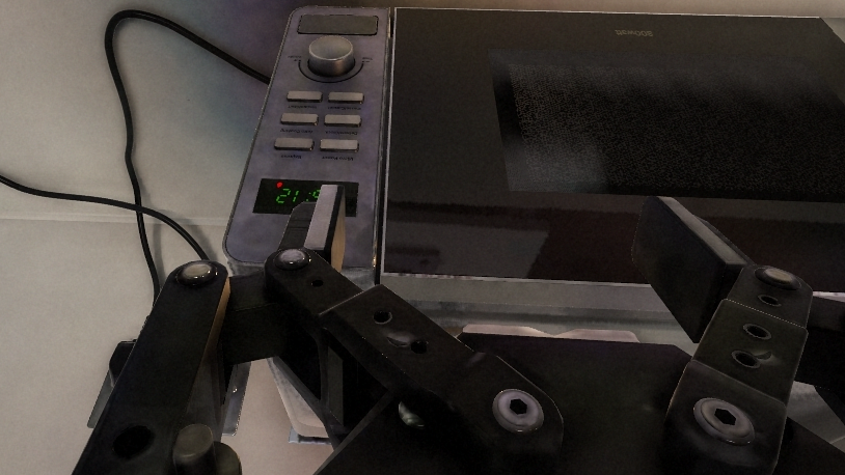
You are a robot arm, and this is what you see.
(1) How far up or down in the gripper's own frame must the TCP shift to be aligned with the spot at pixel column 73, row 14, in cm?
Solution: 1.9 centimeters up
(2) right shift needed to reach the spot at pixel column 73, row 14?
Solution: no
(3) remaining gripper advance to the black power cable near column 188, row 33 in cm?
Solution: roughly 30.7 centimeters
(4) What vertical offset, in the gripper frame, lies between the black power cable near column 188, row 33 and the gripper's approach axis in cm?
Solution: 0.3 centimeters up
